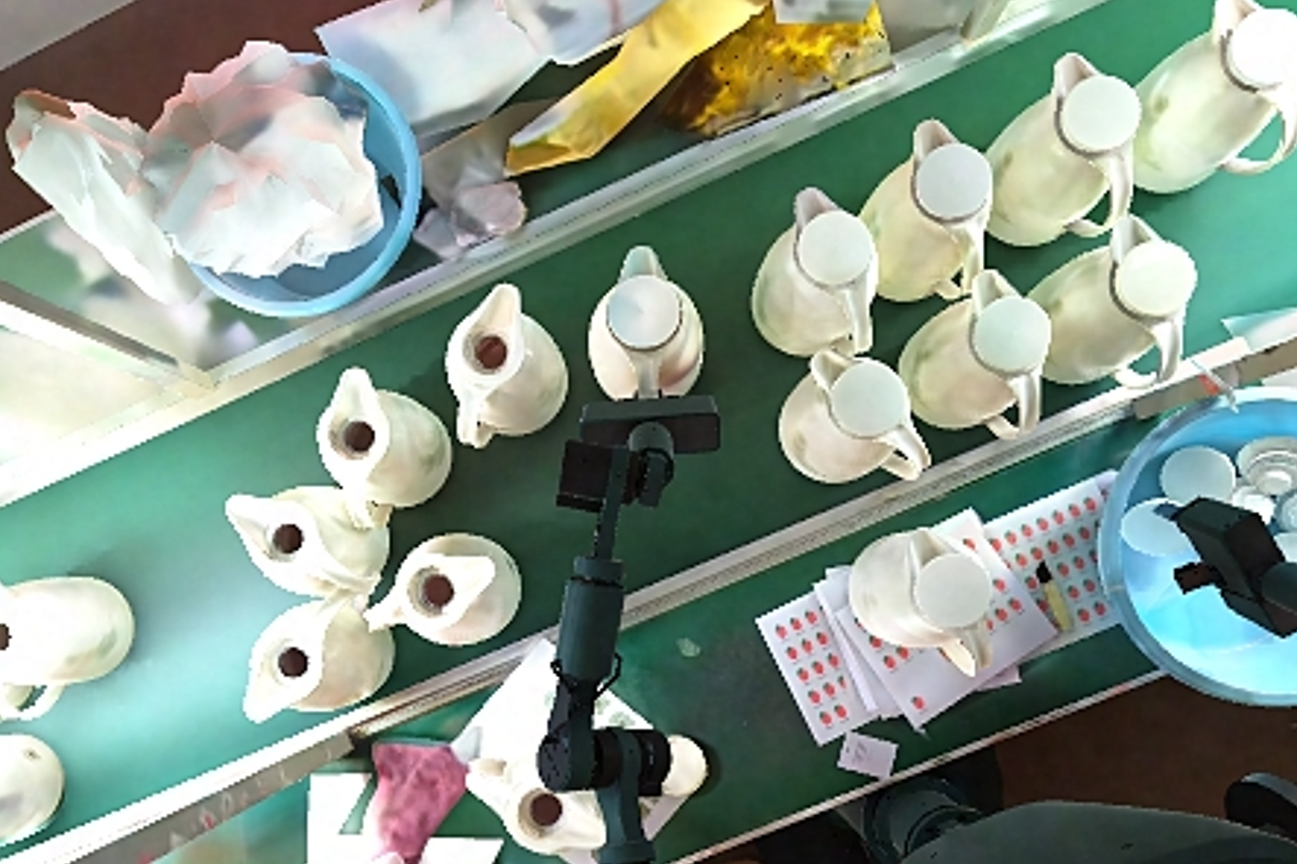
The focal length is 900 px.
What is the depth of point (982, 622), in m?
1.019
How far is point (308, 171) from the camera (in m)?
1.081
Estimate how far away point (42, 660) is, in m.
1.158
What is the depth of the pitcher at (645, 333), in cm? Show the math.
Real size ≈ 17.4 cm
Endpoints: (645, 246), (645, 397)
Apparent size = 397 - 246 = 151 px
Depth = focal length · real size / apparent size = 900 · 17.4 / 151 = 103.7 cm
